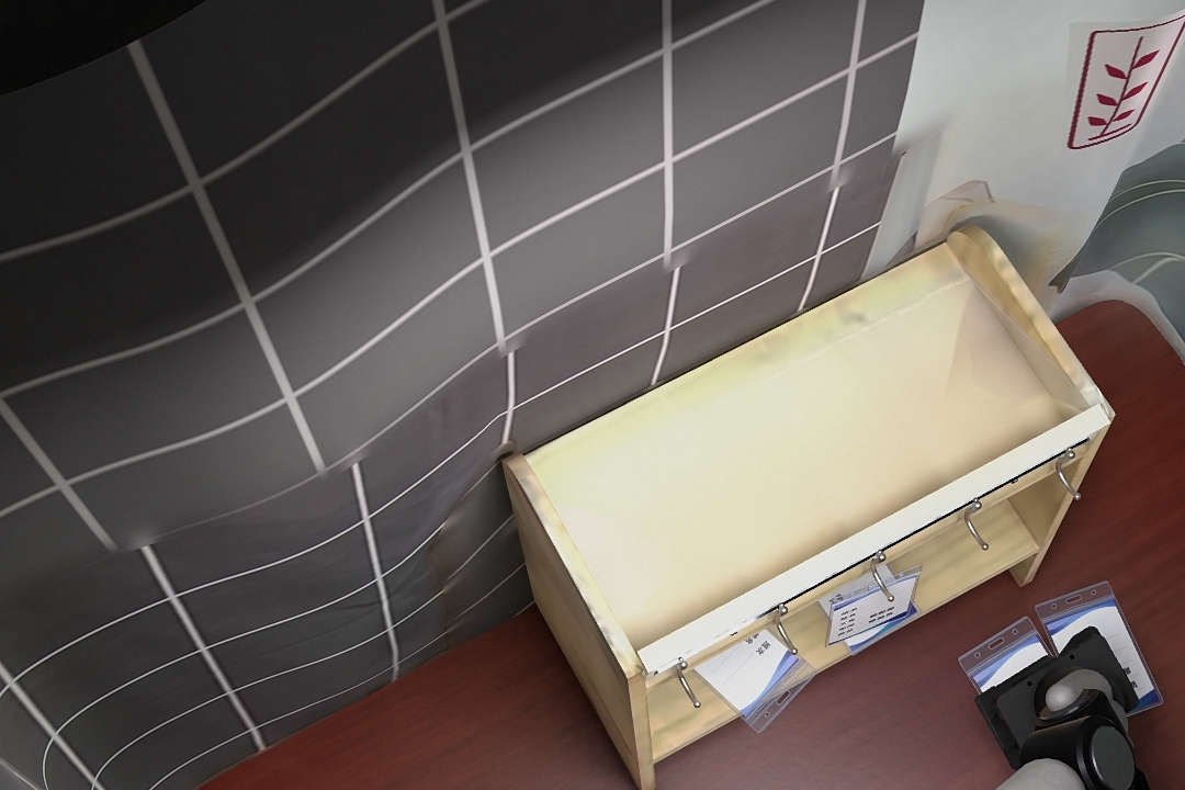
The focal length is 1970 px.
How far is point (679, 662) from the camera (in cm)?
133.1
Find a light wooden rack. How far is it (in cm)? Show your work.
Position in the image: (923, 447)
Endpoints: (555, 637), (1072, 351)
Apparent span = √((1072 - 555)² + (637 - 351)²) = 591 px
Actual span ≈ 45.5 cm
Distance from the camera = focal length · actual span / apparent span = 1970 · 45.5 / 591 = 151.7 cm
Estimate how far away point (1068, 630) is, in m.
1.712
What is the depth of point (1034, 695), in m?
1.530
